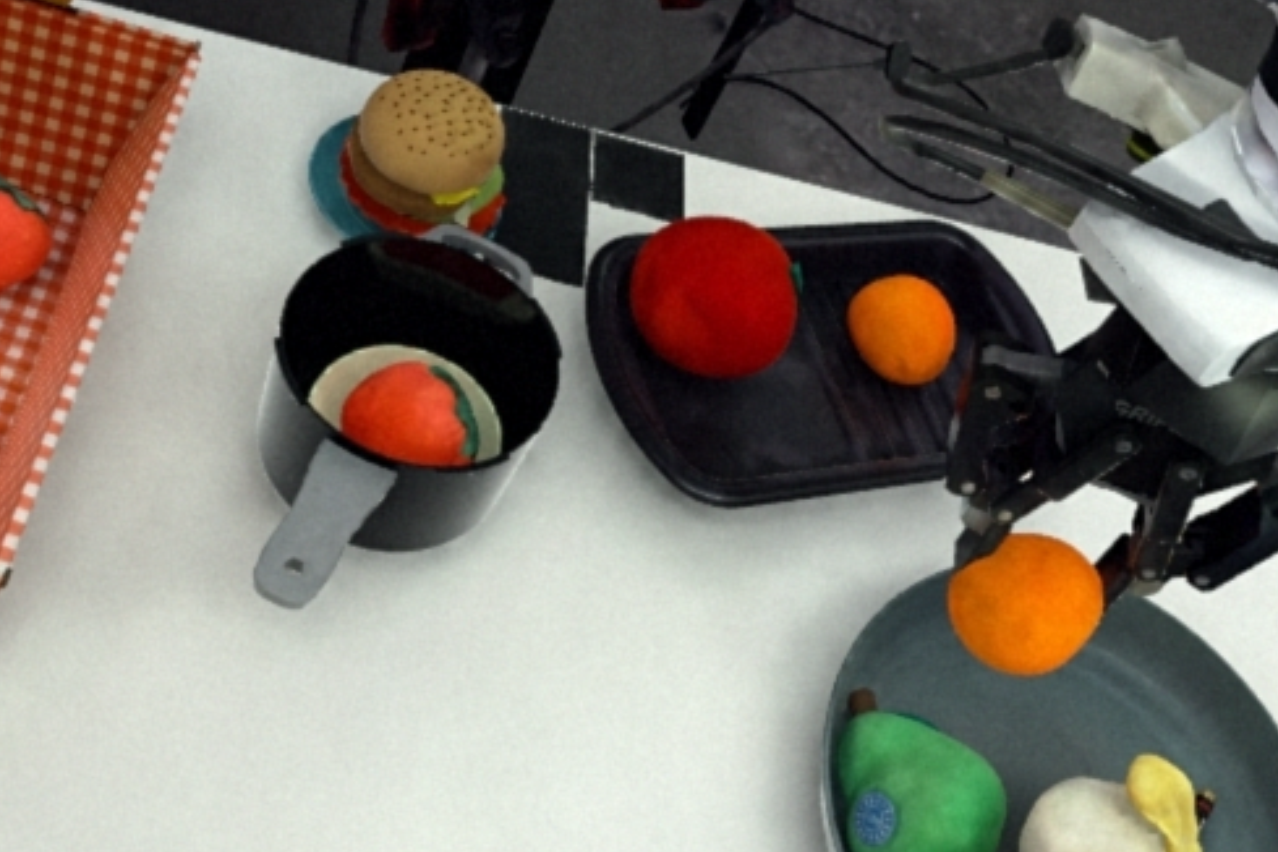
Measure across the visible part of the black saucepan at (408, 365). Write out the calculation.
Actual span: about 13.2 cm
Edge pixels: (403, 553), (413, 237)
Span in the image = sqrt((413 - 403)^2 + (553 - 237)^2) = 316 px
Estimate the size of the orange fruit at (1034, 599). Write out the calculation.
Actual span: about 5.6 cm
Edge pixels: (968, 648), (1089, 560)
Span in the image = sqrt((1089 - 968)^2 + (648 - 560)^2) = 150 px
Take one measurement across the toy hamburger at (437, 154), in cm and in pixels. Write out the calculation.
Actual span: about 7.9 cm
Edge pixels: (339, 154), (501, 154)
Span in the image = 501 - 339 = 162 px
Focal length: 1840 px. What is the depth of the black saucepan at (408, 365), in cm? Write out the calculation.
Depth = focal length * actual span / span in the image = 1840 * 13.2 / 316 = 76.9 cm
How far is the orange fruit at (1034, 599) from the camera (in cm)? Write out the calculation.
Depth = focal length * actual span / span in the image = 1840 * 5.6 / 150 = 68.7 cm
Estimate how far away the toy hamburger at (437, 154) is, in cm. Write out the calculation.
Depth = focal length * actual span / span in the image = 1840 * 7.9 / 162 = 89.7 cm
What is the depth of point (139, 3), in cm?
190.5
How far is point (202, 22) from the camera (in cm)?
192.3
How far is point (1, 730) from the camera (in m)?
0.674
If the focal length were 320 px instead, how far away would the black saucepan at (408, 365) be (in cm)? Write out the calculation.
Depth = focal length * actual span / span in the image = 320 * 13.2 / 316 = 13.4 cm
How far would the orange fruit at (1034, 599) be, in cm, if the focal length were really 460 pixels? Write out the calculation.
Depth = focal length * actual span / span in the image = 460 * 5.6 / 150 = 17.2 cm
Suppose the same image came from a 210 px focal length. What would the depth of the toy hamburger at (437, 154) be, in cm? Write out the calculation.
Depth = focal length * actual span / span in the image = 210 * 7.9 / 162 = 10.2 cm
